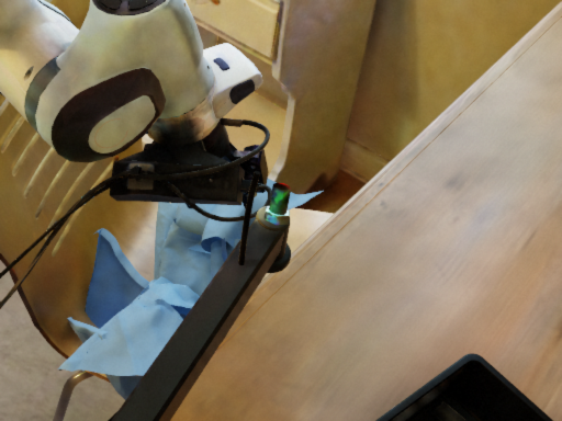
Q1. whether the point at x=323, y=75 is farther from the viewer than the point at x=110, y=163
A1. Yes

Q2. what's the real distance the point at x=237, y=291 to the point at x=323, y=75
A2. That's roughly 126 centimetres.

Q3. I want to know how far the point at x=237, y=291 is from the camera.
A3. Maybe 51 centimetres.

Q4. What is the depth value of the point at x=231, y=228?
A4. I'd say 114 centimetres.

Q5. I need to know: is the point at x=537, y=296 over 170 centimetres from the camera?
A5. No

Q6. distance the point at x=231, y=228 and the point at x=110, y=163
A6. Somewhere around 25 centimetres.

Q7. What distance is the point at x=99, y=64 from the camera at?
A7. Somewhere near 72 centimetres.

